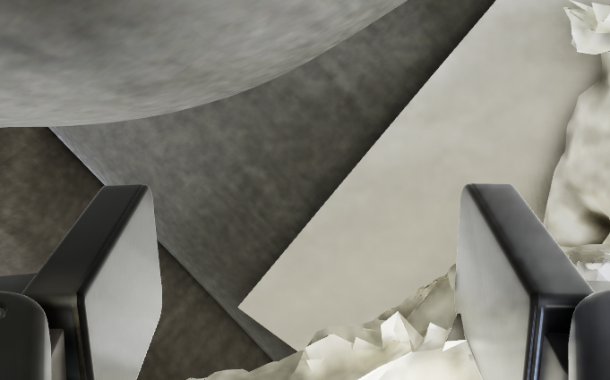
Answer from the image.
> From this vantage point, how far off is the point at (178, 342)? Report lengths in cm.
The point at (178, 342) sits about 25.6 cm away.
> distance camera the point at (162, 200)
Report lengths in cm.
23.3 cm or so.
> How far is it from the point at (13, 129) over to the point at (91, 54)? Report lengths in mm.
roughly 171 mm
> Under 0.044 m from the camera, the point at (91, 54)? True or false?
False
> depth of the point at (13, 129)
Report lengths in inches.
It's roughly 9.9 in from the lens.
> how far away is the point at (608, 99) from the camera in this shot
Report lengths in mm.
That's 172 mm.
